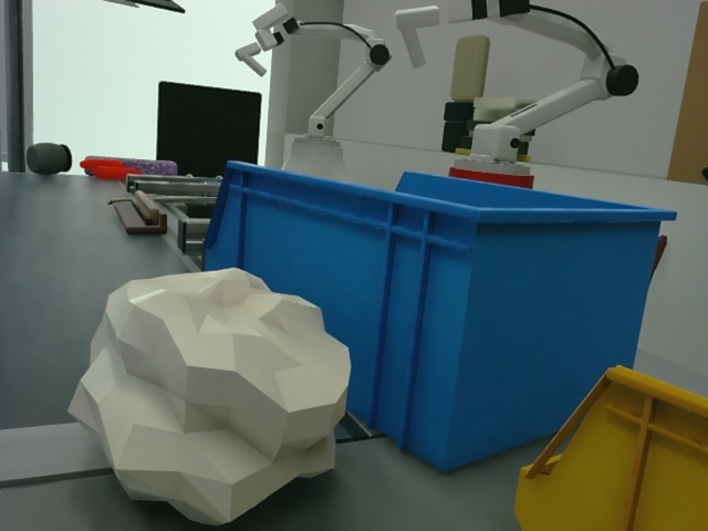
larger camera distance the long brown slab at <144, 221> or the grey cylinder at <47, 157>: The grey cylinder
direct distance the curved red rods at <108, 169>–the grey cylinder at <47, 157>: 112 mm
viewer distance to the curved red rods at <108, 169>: 1273 mm
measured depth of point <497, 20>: 696 mm
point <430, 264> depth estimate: 262 mm
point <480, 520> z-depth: 234 mm
